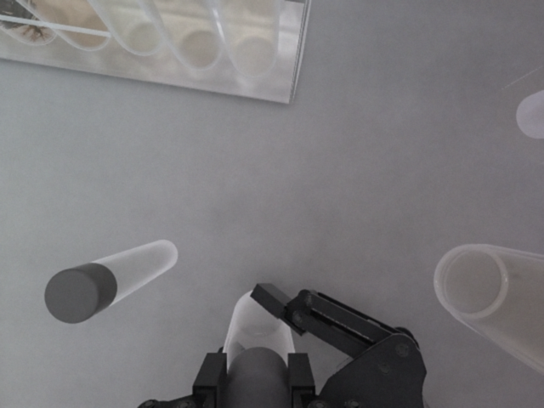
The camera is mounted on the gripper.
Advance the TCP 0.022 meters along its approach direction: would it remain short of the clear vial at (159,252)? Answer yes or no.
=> Yes
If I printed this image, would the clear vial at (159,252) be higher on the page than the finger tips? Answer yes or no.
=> Yes.
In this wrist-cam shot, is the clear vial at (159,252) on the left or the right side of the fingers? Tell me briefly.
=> Looks like left.
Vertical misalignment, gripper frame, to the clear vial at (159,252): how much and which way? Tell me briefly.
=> Estimate: 0.041 meters up.
